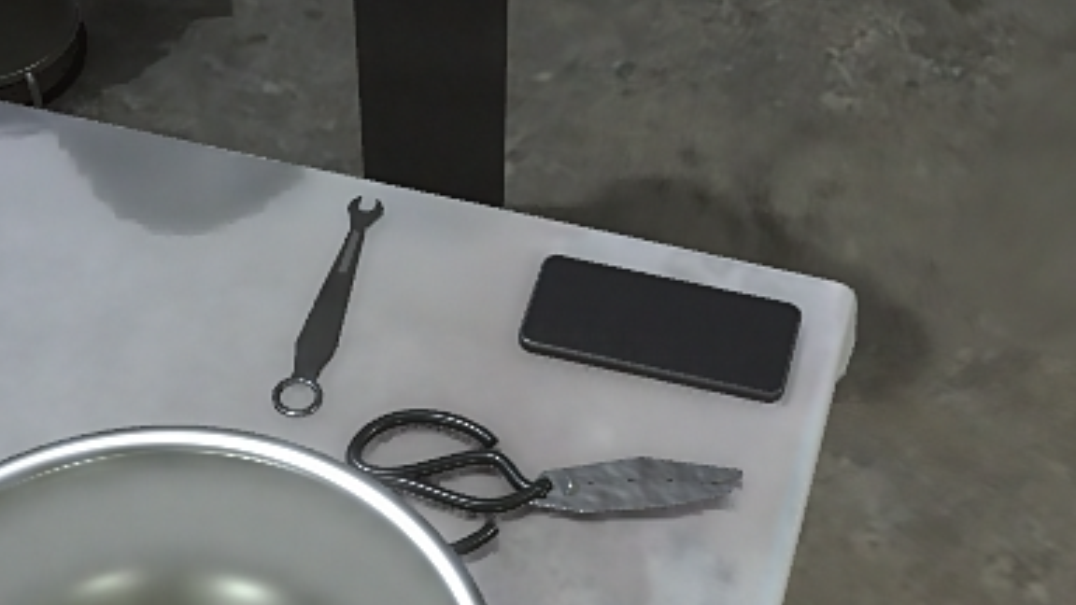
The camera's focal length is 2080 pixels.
Looking at this picture, how long is the black phone at <559, 309>? Report lengths in metres.

About 0.16 meters.

Length of the straight line joining the black-handled scissors at <657, 477> and the black phone at <559, 309>? Report lengths in metres.

About 0.14 meters.

what is distance of the metal wrench at <326, 340> to the camera
Report lengths in metres.

About 1.27 meters.

